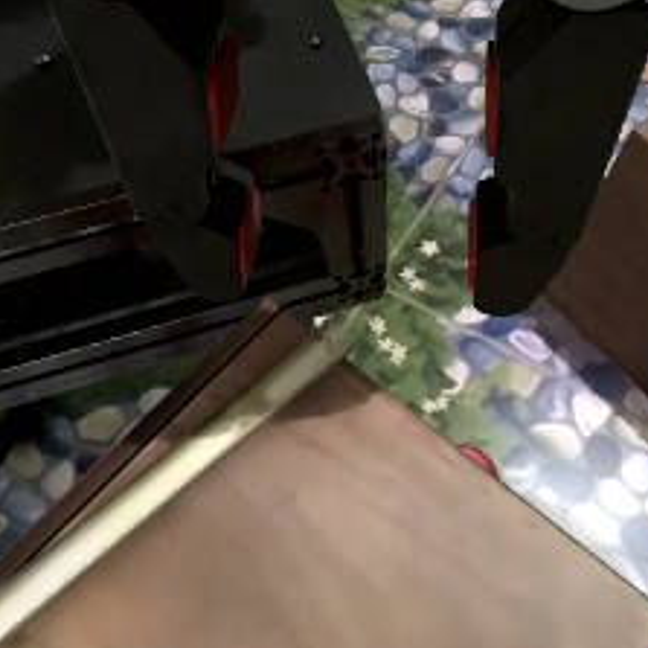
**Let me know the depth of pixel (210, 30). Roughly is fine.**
approx. 19 cm

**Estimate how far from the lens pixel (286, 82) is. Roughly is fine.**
approx. 33 cm

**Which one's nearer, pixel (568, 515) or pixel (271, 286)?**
pixel (271, 286)

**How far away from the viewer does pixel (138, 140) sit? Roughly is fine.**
approx. 21 cm

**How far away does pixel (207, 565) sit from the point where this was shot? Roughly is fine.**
approx. 27 cm

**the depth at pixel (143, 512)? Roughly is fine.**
approx. 27 cm

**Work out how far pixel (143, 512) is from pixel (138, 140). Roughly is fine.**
approx. 16 cm

